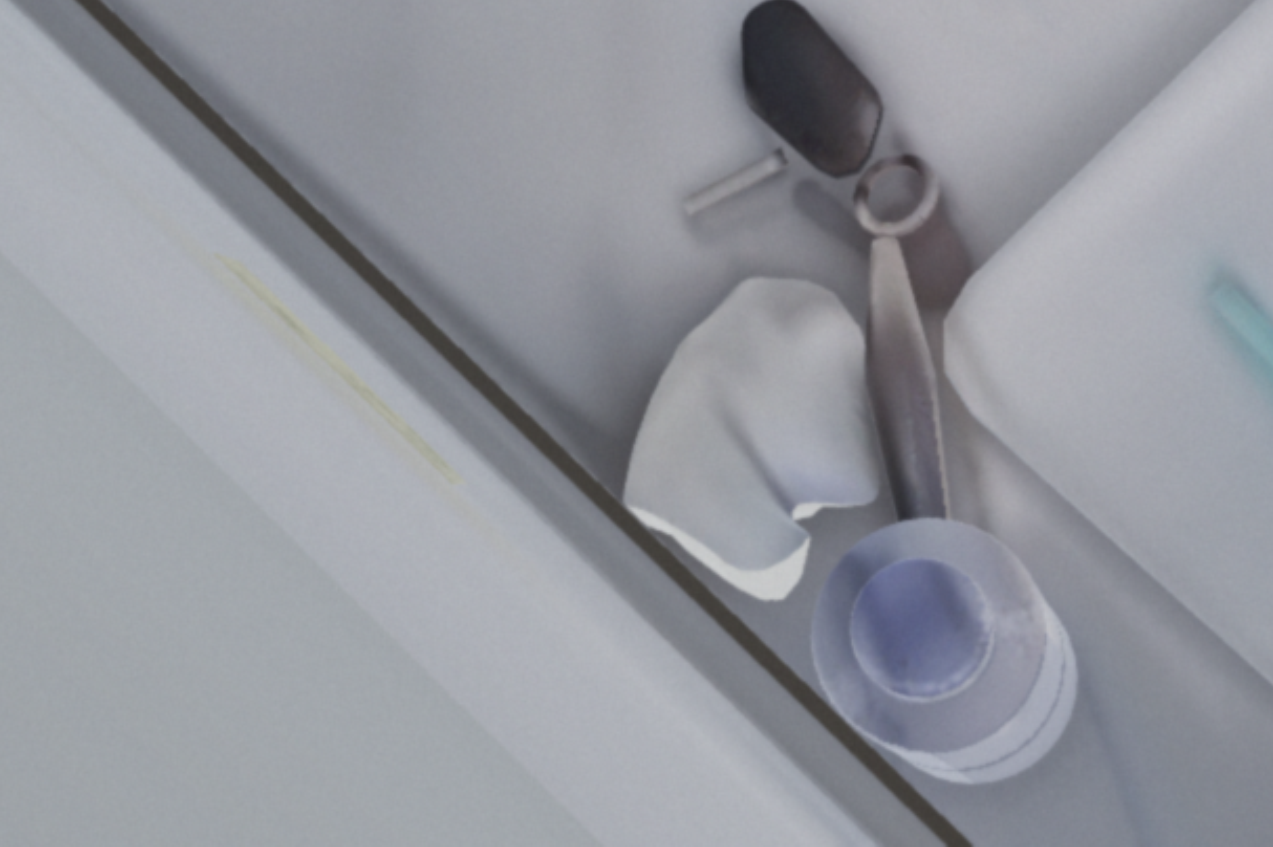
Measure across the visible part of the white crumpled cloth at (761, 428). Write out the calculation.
Physical span ≈ 7.0 cm
Endpoints: (675, 350), (844, 505)
Span in the image = √((844 − 675)² + (505 − 350)²) = 229 px
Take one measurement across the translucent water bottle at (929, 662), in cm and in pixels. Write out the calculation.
Physical span ≈ 6.4 cm
Endpoints: (845, 718), (1039, 591)
Span in the image = √((1039 − 845)² + (718 − 591)²) = 232 px
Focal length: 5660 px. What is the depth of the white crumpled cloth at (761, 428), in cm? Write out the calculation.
Depth = focal length × physical span ÷ span in the image = 5660 × 7.0 ÷ 229 = 173.0 cm
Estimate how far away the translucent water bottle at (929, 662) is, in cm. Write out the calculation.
Depth = focal length × physical span ÷ span in the image = 5660 × 6.4 ÷ 232 = 156.1 cm
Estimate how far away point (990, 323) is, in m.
1.733
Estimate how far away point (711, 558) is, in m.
1.701
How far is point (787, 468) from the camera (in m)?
1.724
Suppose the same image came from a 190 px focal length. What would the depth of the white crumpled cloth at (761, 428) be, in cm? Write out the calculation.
Depth = focal length × physical span ÷ span in the image = 190 × 7.0 ÷ 229 = 5.8 cm
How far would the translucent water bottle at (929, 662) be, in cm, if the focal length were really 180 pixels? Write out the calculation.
Depth = focal length × physical span ÷ span in the image = 180 × 6.4 ÷ 232 = 5.0 cm
